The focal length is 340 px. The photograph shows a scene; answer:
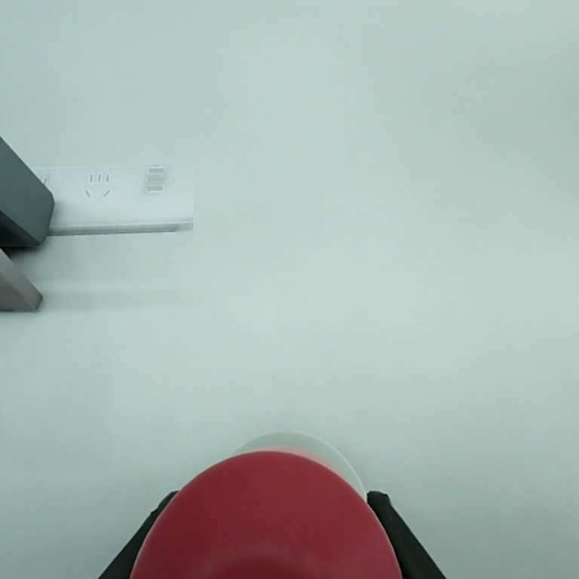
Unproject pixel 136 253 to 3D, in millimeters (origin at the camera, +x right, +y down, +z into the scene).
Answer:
(-114, -27, 255)

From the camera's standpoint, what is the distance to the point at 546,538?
0.672ft

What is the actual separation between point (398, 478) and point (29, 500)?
21.6 cm

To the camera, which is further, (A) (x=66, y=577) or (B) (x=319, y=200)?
(B) (x=319, y=200)

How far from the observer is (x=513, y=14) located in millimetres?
403

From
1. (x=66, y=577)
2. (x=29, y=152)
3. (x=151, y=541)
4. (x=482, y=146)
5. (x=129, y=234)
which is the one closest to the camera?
(x=151, y=541)

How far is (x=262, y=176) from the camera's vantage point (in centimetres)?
28.9

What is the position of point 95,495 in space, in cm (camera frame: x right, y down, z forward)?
(-11.2, 11.9, 19.7)

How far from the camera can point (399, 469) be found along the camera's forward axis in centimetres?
21.3

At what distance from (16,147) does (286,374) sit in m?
0.289

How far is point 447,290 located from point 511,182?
0.432 ft

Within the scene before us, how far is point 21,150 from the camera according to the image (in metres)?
0.282

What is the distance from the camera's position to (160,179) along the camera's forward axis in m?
0.281

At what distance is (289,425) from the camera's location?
218 mm

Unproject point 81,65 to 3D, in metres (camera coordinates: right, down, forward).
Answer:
(-0.197, -0.211, 0.323)

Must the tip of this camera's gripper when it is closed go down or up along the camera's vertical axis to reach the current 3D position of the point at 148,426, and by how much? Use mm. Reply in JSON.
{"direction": "down", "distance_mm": 27}

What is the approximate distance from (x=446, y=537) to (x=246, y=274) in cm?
20.8

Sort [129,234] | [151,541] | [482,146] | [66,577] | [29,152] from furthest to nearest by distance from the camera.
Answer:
[482,146]
[29,152]
[129,234]
[66,577]
[151,541]

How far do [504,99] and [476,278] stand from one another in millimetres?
212

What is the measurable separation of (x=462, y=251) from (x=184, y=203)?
0.227 meters

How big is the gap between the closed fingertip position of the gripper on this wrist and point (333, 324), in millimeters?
162

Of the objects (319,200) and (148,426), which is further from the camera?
(319,200)

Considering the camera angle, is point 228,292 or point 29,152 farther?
point 29,152

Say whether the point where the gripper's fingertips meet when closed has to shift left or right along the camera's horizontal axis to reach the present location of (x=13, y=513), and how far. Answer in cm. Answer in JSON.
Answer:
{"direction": "left", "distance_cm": 15.1}

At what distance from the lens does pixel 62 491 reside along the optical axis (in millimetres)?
196

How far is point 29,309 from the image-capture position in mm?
229

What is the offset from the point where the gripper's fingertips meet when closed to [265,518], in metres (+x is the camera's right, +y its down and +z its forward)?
(0.000, -0.022, -0.036)
